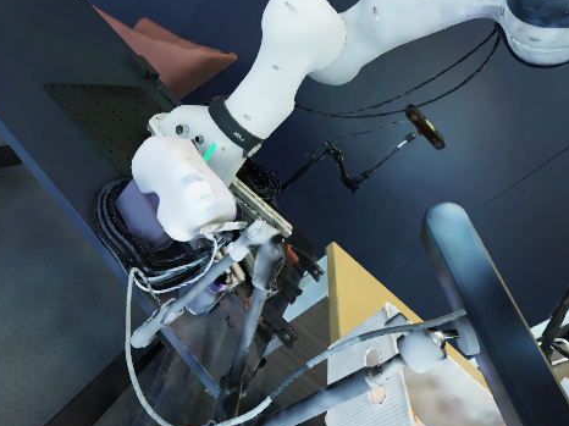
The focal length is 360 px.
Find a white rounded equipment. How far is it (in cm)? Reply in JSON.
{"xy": [159, 188], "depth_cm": 54.6}
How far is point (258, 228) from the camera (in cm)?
39.0
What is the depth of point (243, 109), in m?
0.662
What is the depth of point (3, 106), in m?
0.592
